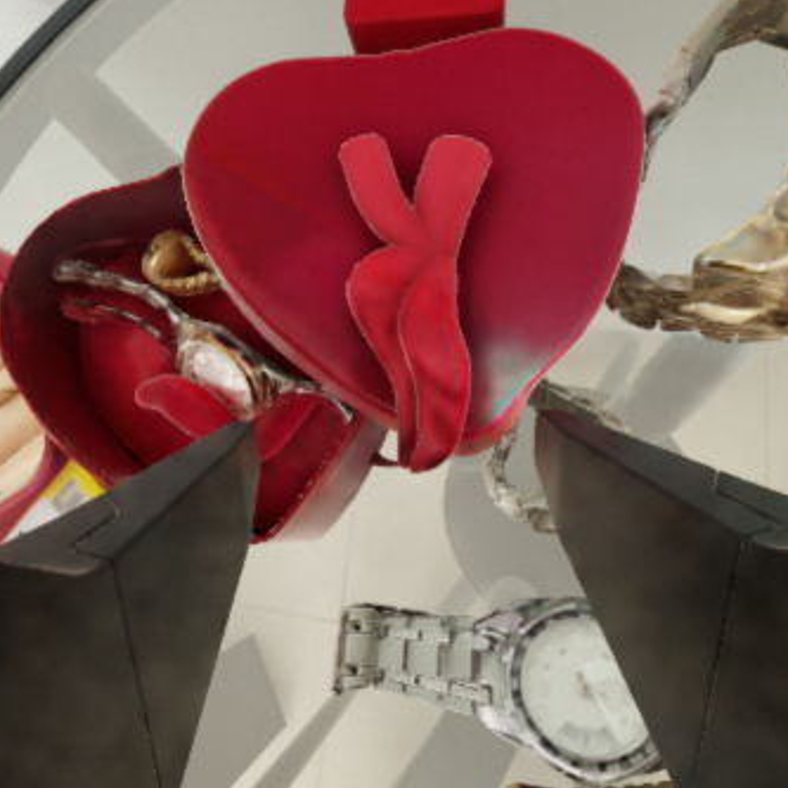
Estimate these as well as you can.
1. From this photo, how wide is the red heart-shaped lid at (453,256)?
Options: 70 cm | 40 cm | 13 cm | 23 cm
13 cm
2. Report the point-to-point distance between the red heart-shaped lid at (453,256) and the watch at (197,344).
Options: 9 cm | 5 cm
9 cm
